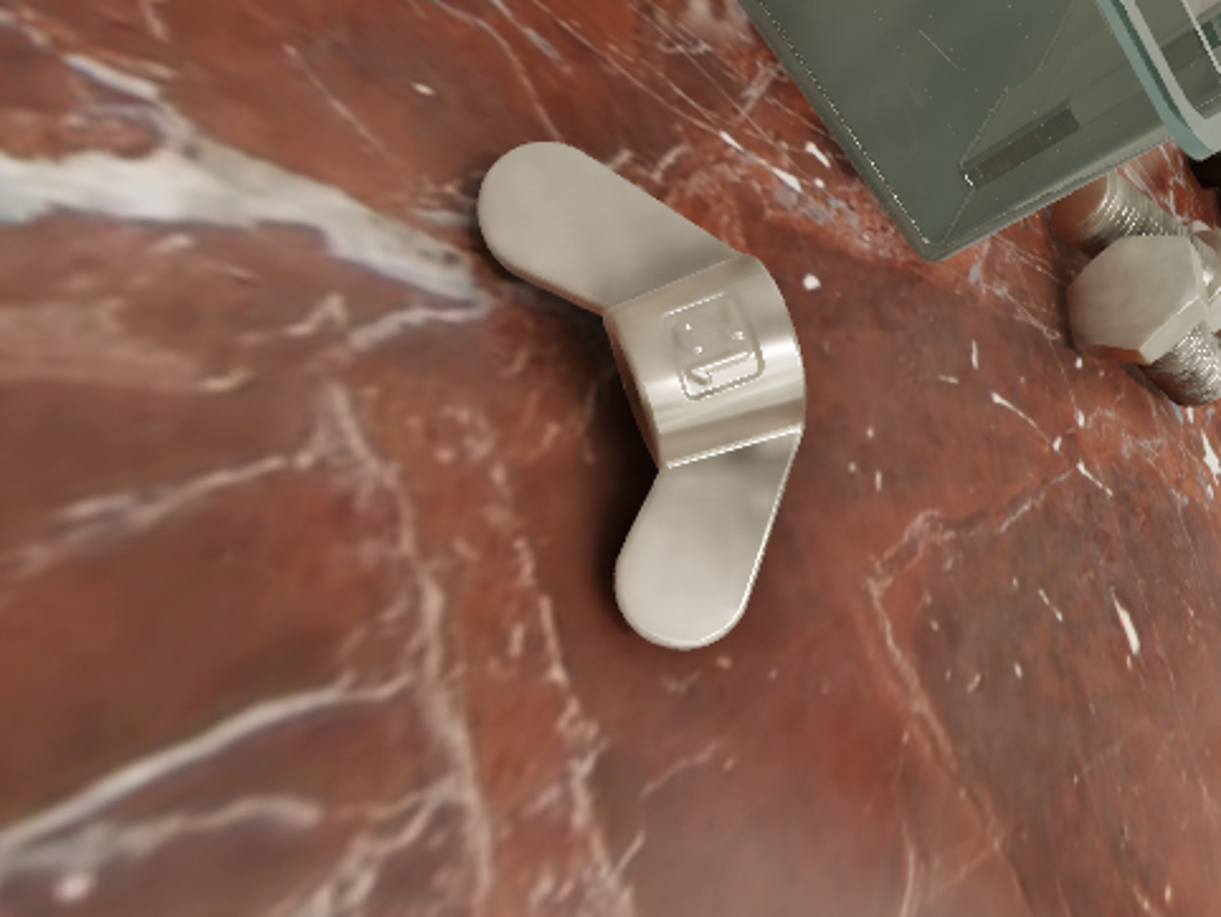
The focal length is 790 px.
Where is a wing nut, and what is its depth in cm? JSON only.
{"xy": [718, 500], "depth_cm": 8.2}
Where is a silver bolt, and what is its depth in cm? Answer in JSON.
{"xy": [1146, 287], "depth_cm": 15.8}
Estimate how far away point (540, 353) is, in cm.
8.6
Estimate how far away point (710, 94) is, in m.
0.12
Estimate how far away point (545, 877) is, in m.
0.07
